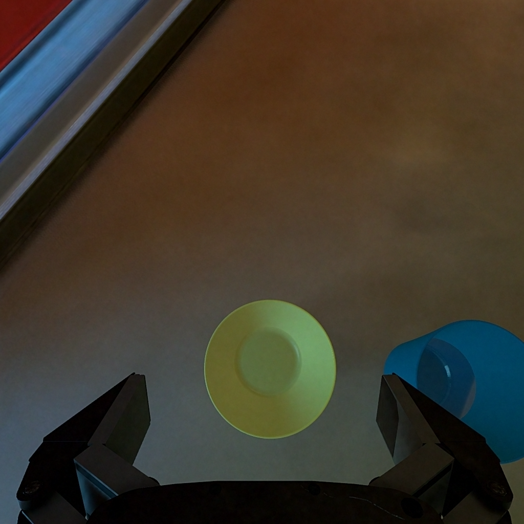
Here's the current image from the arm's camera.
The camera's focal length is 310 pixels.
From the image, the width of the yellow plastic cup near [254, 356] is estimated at 8.1 centimetres.
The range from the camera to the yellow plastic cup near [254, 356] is 26.9 centimetres.
